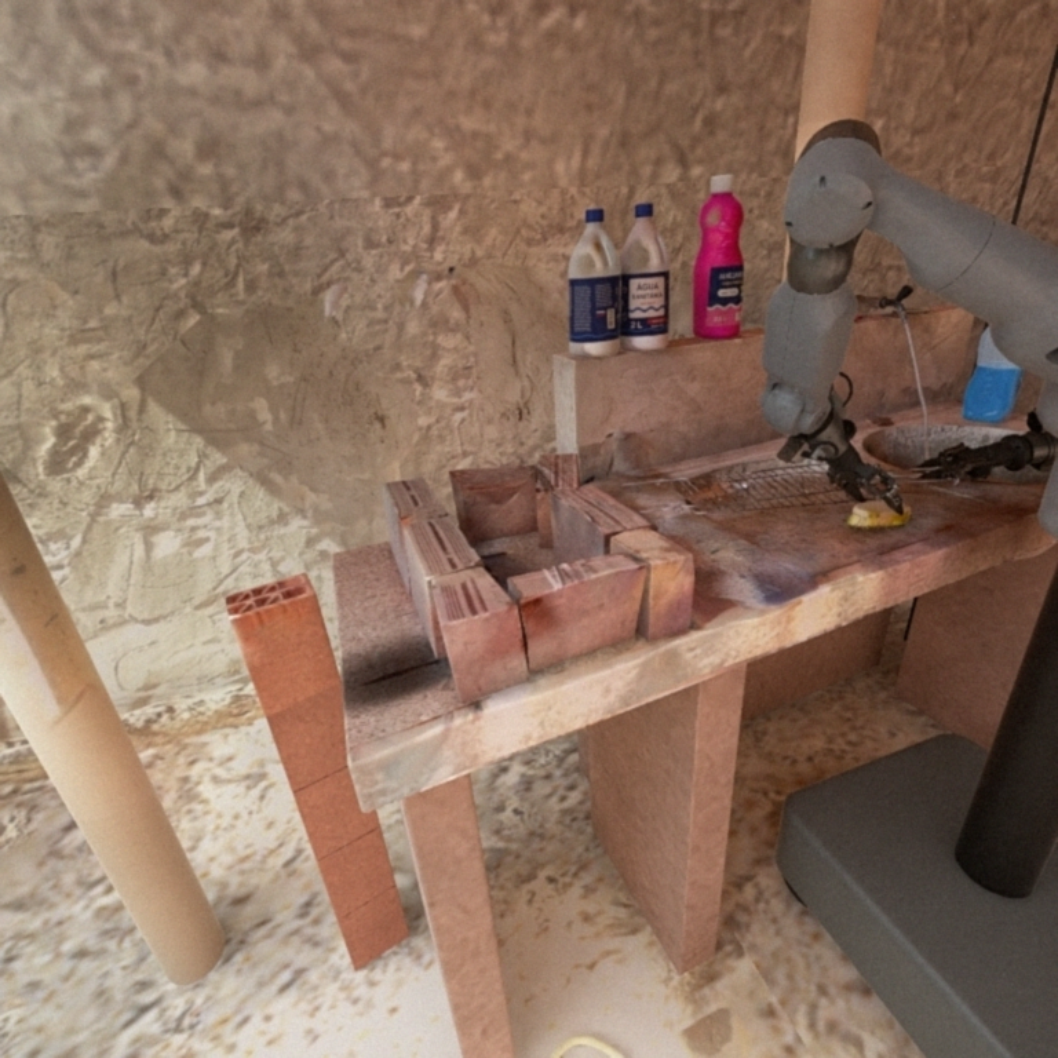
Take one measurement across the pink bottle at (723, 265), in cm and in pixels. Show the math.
Physical size ~ 10.4 cm
Endpoints: (694, 265), (743, 265)
Size in the image = 743 - 694 = 49 px
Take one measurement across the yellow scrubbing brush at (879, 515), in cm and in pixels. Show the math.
Physical size ~ 10.3 cm
Endpoints: (851, 515), (910, 515)
Size in the image = 910 - 851 = 59 px
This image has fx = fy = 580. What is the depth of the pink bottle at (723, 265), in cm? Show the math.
Distance from the camera = focal length * physical size / size in the image = 580 * 10.4 / 49 = 123.1 cm
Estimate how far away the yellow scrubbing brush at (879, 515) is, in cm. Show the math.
Distance from the camera = focal length * physical size / size in the image = 580 * 10.3 / 59 = 101.3 cm
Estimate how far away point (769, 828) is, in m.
1.55
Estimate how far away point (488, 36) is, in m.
1.40
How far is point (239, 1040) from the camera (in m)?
1.21
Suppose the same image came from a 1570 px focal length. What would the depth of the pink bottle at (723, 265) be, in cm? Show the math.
Distance from the camera = focal length * physical size / size in the image = 1570 * 10.4 / 49 = 333.2 cm
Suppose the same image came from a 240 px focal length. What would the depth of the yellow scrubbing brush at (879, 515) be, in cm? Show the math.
Distance from the camera = focal length * physical size / size in the image = 240 * 10.3 / 59 = 41.9 cm
